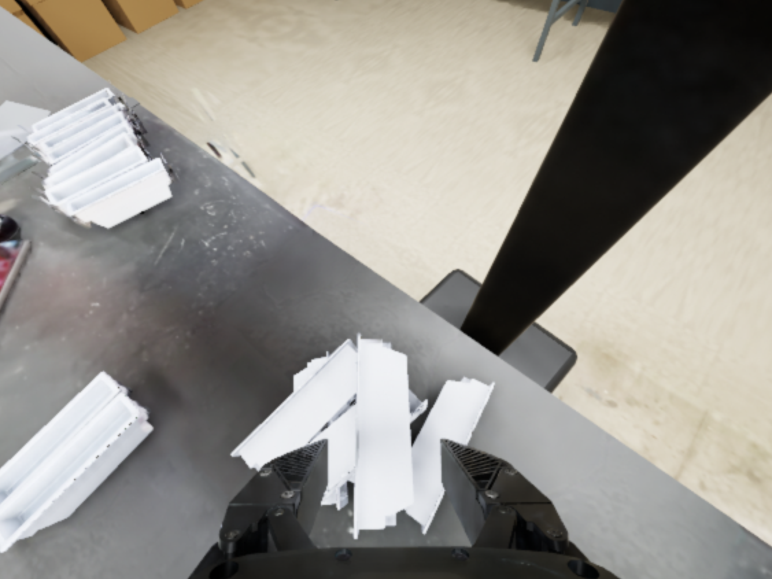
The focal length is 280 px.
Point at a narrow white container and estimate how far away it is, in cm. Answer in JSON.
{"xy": [129, 188], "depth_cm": 39.4}
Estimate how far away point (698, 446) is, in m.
1.052
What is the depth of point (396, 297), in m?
0.339
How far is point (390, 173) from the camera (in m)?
1.754
